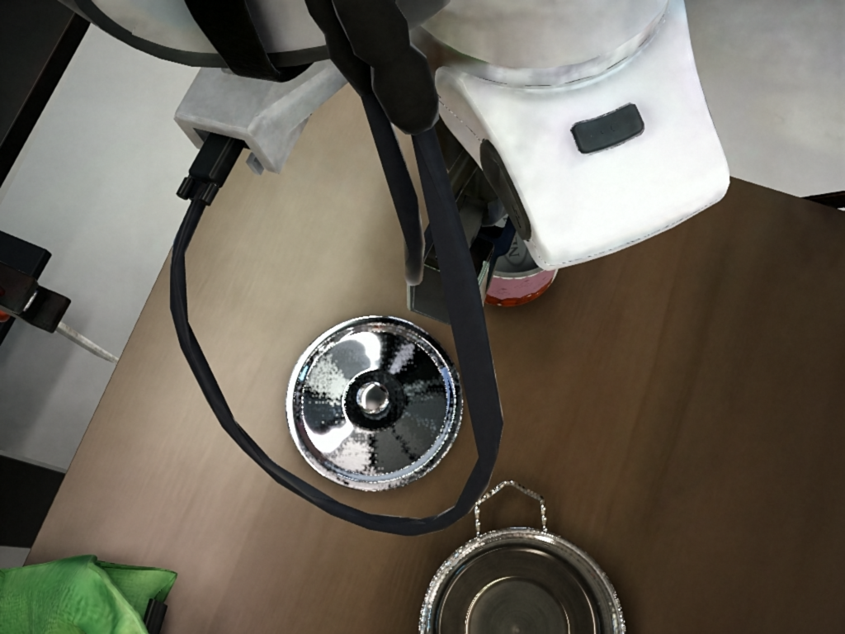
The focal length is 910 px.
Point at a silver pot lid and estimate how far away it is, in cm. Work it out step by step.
Position in the image: (346, 398)
Opposite edges: (311, 466), (437, 340)
Size in the image = sqrt((437 - 311)**2 + (466 - 340)**2) = 178 px
Physical size ~ 9.8 cm
Depth = focal length * physical size / size in the image = 910 * 9.8 / 178 = 50.1 cm
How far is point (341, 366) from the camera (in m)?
0.508
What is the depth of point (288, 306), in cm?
52.1
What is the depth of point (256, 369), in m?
0.511
